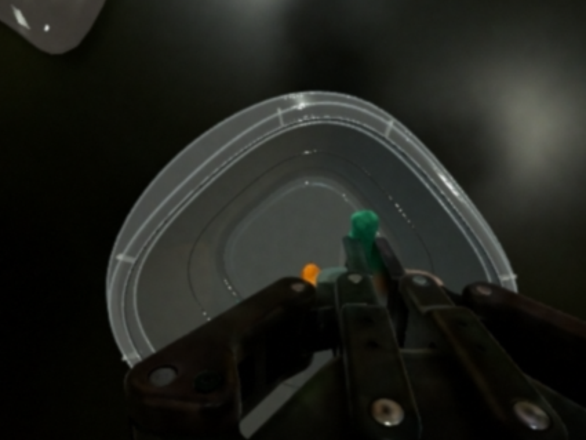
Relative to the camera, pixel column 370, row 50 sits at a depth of 228 mm.
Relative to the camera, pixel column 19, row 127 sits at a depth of 235 mm.
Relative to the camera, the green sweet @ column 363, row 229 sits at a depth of 157 mm.
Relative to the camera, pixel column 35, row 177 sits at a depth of 239 mm.
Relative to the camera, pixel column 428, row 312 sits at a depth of 98 mm.
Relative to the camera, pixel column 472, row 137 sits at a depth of 237 mm.
